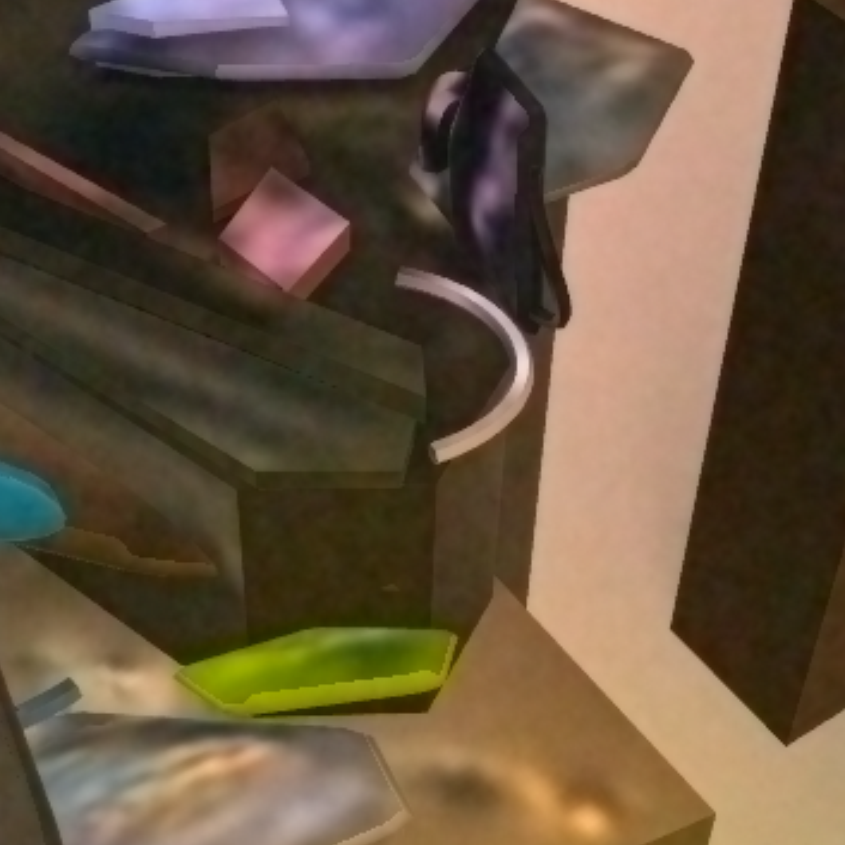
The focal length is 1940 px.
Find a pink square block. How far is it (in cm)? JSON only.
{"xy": [271, 235], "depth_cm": 62.1}
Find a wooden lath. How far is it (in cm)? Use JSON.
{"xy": [13, 161], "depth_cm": 65.8}
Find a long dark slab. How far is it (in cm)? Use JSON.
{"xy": [216, 412], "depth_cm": 57.6}
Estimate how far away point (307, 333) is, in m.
0.590
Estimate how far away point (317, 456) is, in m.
0.561
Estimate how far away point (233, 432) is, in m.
0.570
